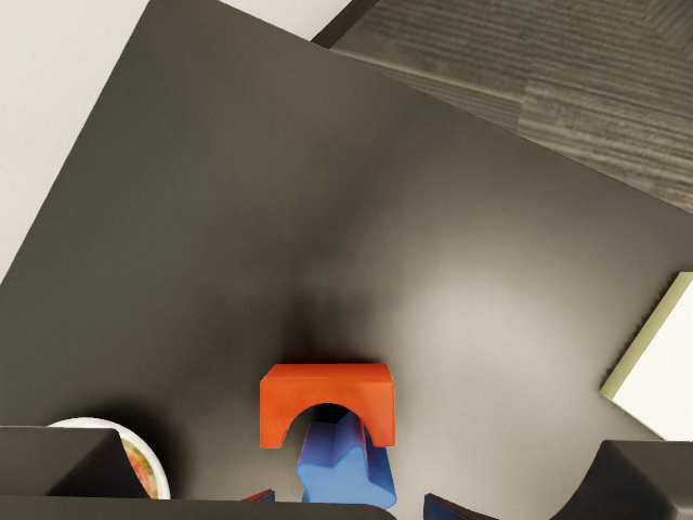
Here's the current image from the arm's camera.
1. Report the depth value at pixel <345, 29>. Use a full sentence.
From the viewpoint of this photo, pixel <345, 29> is 100.5 centimeters away.
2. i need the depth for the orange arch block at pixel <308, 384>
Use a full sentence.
From where the picture was taken, the orange arch block at pixel <308, 384> is about 14.6 centimeters away.
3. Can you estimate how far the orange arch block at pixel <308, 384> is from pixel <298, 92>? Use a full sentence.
A straight line from pixel <298, 92> to the orange arch block at pixel <308, 384> would be 15.4 centimeters long.
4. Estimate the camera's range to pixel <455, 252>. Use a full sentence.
The range from the camera to pixel <455, 252> is 17.9 centimeters.
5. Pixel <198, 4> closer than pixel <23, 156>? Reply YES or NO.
YES
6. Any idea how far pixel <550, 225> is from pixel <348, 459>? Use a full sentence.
The distance of pixel <550, 225> from pixel <348, 459> is about 15.6 centimeters.
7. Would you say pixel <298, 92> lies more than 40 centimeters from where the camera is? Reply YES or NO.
NO
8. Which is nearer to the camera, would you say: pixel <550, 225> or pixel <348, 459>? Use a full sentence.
Pixel <550, 225> and pixel <348, 459> differ in depth, and the closer of them is pixel <348, 459>.
